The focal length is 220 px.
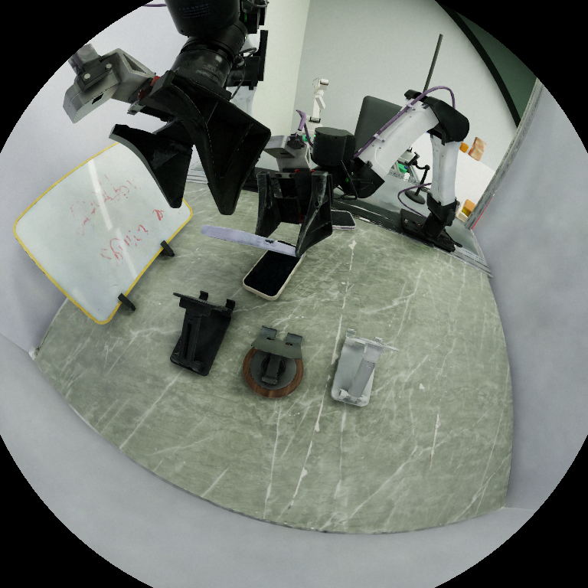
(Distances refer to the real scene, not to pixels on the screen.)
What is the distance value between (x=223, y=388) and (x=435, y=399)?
1.230ft

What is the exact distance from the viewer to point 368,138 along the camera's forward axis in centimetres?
131.6

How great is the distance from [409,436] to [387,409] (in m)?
0.067

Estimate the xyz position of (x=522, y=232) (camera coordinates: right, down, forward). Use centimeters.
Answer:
(73.1, -19.7, 43.1)

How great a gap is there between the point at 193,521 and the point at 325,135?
0.565 metres

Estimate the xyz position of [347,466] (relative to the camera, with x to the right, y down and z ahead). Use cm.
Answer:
(7.9, 25.7, 25.9)

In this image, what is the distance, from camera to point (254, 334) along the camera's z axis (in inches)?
14.61

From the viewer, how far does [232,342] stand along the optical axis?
1.171 ft

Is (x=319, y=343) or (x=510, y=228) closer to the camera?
(x=319, y=343)

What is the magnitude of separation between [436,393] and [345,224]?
1.486 feet

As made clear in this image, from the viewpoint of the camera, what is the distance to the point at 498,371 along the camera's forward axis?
36.6 cm

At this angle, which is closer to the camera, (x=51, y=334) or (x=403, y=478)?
(x=403, y=478)

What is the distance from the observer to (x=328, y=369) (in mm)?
350

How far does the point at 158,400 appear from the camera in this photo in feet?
0.921

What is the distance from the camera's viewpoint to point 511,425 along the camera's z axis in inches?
11.16

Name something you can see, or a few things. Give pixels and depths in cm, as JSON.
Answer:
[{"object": "black phone stand", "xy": [199, 341], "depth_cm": 34.1}, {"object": "whiteboard", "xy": [79, 243], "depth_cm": 26.9}]

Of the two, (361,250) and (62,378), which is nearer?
(62,378)

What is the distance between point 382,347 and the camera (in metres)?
0.294
